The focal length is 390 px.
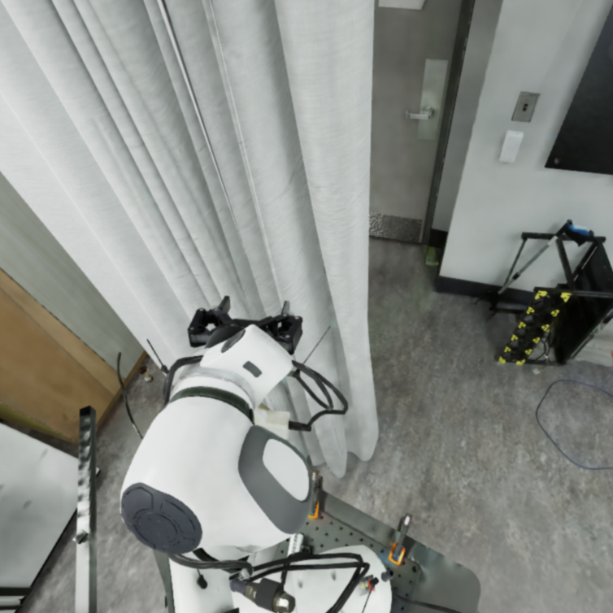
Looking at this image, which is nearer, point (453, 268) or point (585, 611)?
point (585, 611)

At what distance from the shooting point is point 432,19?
1.638 m

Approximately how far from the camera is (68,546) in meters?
1.891

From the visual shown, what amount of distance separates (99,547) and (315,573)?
5.872ft

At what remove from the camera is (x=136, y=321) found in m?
1.163

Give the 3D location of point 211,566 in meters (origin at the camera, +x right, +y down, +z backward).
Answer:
(-0.080, 0.223, -0.348)

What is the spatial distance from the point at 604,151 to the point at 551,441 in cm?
133.2

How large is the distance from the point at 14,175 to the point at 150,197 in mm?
354

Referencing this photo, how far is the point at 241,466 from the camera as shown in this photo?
1.163 ft

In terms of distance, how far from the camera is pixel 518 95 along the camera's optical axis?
55.41 inches

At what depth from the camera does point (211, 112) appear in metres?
0.520

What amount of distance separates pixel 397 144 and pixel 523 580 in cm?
215.2

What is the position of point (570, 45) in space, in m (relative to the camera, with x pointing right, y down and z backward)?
(0.878, -0.866, -1.232)

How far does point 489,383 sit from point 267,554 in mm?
1577

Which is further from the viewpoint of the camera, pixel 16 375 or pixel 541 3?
pixel 16 375

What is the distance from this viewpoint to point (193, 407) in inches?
14.37

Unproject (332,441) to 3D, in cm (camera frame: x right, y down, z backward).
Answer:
(10.0, 49.6, -144.9)

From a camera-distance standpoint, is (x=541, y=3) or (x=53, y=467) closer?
(x=541, y=3)

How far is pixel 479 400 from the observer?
6.618ft

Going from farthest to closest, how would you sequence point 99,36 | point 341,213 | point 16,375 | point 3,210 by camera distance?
1. point 16,375
2. point 3,210
3. point 341,213
4. point 99,36

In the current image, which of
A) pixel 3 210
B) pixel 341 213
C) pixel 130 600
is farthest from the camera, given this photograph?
pixel 130 600

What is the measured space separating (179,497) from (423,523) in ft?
5.805

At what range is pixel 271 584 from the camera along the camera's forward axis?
1.117 ft
